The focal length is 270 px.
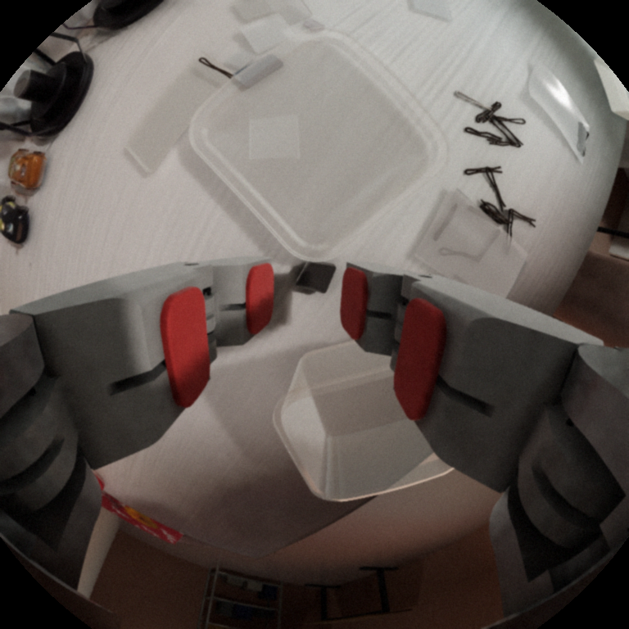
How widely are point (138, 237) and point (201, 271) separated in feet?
0.479

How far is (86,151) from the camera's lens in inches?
5.56

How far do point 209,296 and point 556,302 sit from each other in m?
0.310

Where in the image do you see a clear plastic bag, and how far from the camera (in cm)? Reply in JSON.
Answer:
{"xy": [468, 255], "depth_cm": 17.6}

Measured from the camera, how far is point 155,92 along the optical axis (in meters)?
0.130

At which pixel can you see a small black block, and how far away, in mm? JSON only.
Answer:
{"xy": [311, 279], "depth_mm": 178}

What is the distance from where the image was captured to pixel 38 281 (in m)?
0.182

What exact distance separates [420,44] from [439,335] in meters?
0.233

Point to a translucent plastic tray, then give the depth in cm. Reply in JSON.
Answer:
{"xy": [348, 136], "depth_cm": 15.0}

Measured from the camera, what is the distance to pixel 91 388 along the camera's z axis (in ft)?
0.125

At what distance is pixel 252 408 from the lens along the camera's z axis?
0.231m

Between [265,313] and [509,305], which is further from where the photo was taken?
[265,313]

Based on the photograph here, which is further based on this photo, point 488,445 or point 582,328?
point 582,328

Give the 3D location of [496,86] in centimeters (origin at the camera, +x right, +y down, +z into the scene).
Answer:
(15.4, -19.3, 12.6)

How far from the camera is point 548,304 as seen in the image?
0.644 ft

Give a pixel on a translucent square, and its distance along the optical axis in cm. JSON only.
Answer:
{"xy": [262, 131], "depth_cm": 14.4}

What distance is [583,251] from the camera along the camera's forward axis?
175mm

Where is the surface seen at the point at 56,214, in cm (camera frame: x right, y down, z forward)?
(-25.5, -9.8, 15.9)

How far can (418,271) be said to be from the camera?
0.613 feet

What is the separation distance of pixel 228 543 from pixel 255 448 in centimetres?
35.7

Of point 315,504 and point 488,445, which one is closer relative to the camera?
point 488,445
